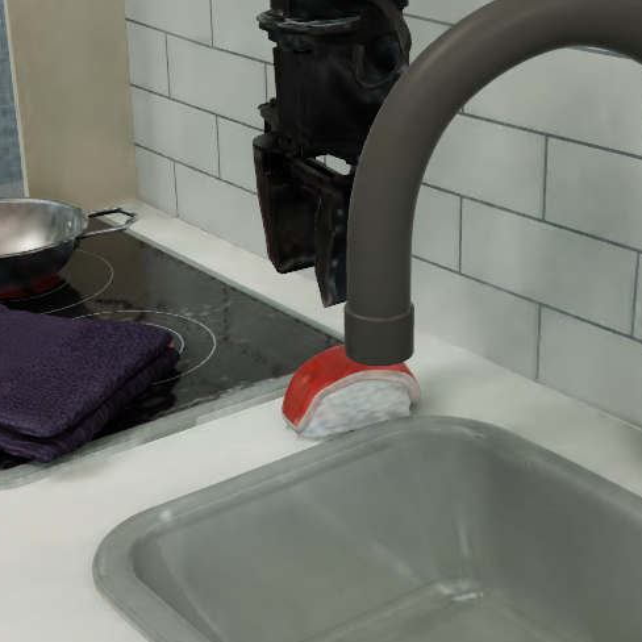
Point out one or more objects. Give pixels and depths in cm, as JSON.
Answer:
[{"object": "folded purple towel", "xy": [65, 386], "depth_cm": 55.0}]

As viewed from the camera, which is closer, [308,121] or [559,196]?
[308,121]

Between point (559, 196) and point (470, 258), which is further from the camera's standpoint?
point (470, 258)

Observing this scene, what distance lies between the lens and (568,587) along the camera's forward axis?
0.523 m

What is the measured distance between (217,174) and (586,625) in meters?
0.356

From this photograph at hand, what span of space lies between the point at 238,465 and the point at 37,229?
10.48 inches

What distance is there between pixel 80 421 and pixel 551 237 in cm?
20.8

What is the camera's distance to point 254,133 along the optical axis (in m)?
0.729

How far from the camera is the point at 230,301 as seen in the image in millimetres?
683

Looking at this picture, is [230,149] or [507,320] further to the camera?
[230,149]

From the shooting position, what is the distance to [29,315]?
622 millimetres

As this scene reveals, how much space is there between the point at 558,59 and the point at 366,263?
0.159m

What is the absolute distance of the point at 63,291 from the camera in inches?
27.56

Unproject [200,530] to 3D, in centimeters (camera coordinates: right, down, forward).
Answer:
(-4.4, 7.7, 49.9)

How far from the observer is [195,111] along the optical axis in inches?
30.38

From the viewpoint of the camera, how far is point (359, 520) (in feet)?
1.773

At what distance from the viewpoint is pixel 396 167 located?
1.386 feet

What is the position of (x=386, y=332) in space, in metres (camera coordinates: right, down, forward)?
(0.021, 0.004, 0.442)
